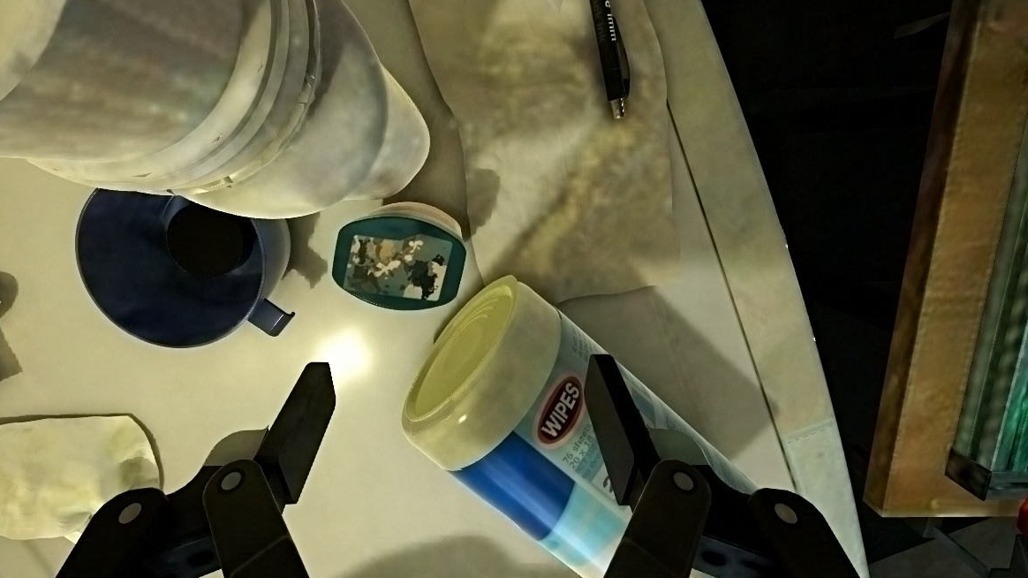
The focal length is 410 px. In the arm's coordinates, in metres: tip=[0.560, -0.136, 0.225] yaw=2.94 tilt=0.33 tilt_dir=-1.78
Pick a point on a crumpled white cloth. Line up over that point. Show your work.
Crumpled white cloth: pixel (65, 470)
Spot straight below the gripper: (460, 256)
Offset right in the image ≈ -0.262 m
Offset up in the image ≈ -0.139 m
Image right, in the arm's axes = (cos(yaw), sin(yaw)) = (cos(2.94), sin(2.94)) = (-0.980, 0.200)
Image up, in the arm's axes = (-sin(yaw), cos(yaw)) = (-0.200, -0.980)
Move = offset right * image right + offset up * image up = -0.262 * (-0.980, 0.200) + (-0.139) * (-0.200, -0.980) = (0.285, 0.084) m
New position = tip + move = (0.560, -0.136) + (0.285, 0.084) = (0.845, -0.052) m
Distance to move = sqrt(0.285^2 + 0.084^2) = 0.297 m
Already lined up (within 0.02 m)? 0.297 >= 0.02, so no
